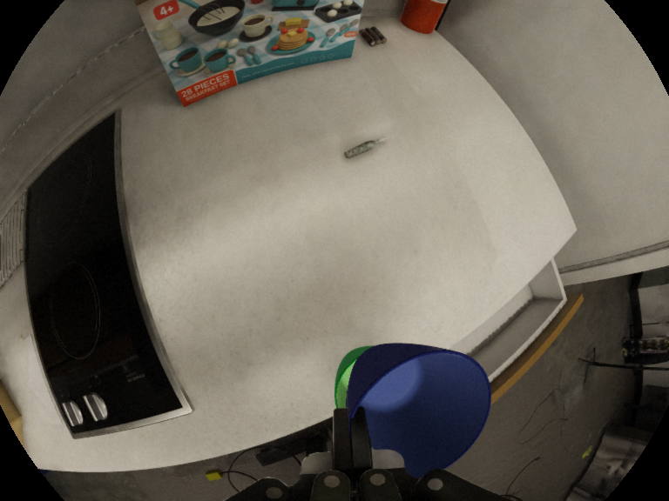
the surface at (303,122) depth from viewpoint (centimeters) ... 30.9
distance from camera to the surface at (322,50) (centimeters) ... 30.9
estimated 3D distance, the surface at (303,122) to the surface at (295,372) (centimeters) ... 30.9
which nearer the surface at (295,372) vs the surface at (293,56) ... surface at (295,372)
